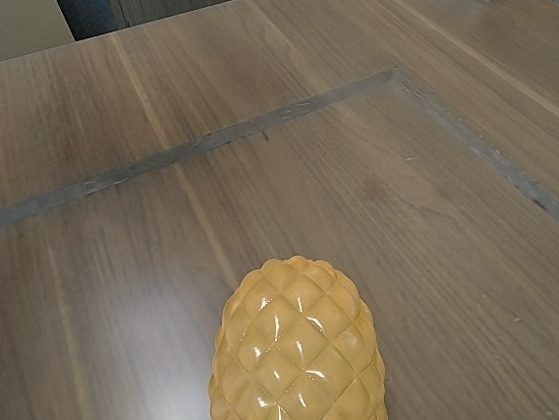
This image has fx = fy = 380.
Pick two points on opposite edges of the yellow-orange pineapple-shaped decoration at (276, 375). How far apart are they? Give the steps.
True size ≈ 8.1 cm
Edge pixels: (209, 380), (384, 369)
Size in the image = √((384 − 209)² + (380 − 369)²) = 175 px
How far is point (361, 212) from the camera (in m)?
0.293
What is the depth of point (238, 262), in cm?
26.9
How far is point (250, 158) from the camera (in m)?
0.326
